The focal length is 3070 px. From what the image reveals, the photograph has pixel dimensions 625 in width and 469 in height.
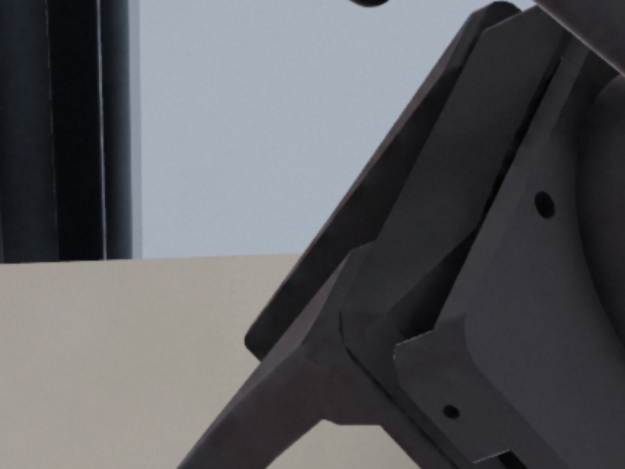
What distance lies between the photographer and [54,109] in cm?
98.1

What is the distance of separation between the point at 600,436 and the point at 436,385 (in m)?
0.025

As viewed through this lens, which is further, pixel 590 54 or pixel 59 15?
pixel 59 15

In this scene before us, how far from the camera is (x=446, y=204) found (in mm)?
433

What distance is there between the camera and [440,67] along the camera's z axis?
0.471 metres

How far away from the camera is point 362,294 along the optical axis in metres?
0.424

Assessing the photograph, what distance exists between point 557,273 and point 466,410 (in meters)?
0.025

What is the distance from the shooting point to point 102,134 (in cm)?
100.7

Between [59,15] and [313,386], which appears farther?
[59,15]

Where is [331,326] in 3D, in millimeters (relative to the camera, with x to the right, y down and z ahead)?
(3, 13, 423)

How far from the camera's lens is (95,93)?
976mm

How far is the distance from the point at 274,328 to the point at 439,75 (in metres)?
0.065

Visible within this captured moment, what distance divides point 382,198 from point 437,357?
0.086 metres

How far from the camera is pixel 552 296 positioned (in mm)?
412

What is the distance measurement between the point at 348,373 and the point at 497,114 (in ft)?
0.153

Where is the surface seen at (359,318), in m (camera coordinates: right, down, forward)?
(0.006, 0.011, 0.420)

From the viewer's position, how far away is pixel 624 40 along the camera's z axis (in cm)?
41.0

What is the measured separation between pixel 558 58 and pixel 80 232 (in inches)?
23.53

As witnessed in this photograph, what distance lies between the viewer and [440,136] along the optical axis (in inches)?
17.60

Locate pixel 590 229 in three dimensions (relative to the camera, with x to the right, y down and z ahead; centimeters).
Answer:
(3.8, -0.1, 41.9)
